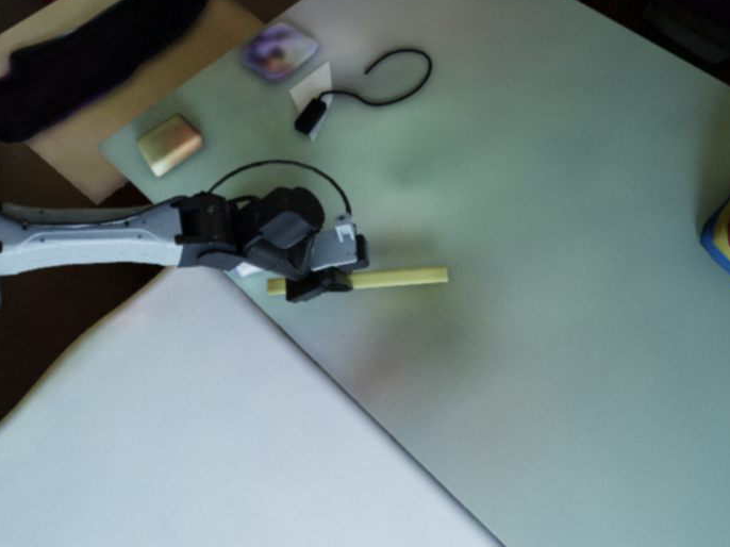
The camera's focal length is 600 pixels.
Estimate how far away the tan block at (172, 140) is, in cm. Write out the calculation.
Physical size: about 9.7 cm
Endpoints: (145, 159), (193, 127)
Size in the image = sqrt((193 - 145)^2 + (159 - 127)^2) = 58 px
Depth = focal length * physical size / size in the image = 600 * 9.7 / 58 = 100.3 cm
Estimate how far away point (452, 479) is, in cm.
82.0
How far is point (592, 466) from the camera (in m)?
0.83
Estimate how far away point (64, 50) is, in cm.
134.6
